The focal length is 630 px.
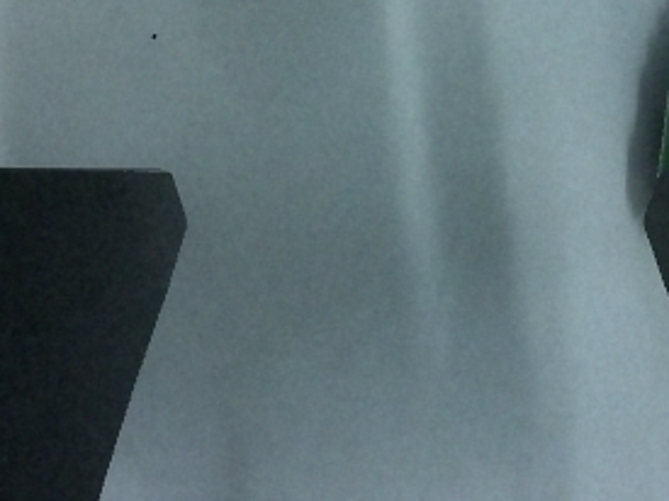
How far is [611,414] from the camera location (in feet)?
0.610

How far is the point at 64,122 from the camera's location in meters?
0.144

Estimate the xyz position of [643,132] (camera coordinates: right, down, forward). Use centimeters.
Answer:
(10.1, -3.6, 18.4)

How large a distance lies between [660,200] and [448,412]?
0.338ft

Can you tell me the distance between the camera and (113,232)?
0.240 ft

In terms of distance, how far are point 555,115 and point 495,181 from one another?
0.097 ft

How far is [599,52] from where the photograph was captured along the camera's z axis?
179 mm

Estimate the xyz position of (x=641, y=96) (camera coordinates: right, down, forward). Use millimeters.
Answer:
(101, -48, 183)

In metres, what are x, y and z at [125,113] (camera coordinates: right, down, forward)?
(-0.053, -0.033, 0.148)

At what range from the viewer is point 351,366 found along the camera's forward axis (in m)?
0.165

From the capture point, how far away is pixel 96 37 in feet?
0.475

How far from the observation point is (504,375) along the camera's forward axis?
176 mm

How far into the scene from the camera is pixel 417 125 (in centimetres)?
16.6

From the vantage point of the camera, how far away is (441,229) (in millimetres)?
169

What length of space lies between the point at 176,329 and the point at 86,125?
55 millimetres
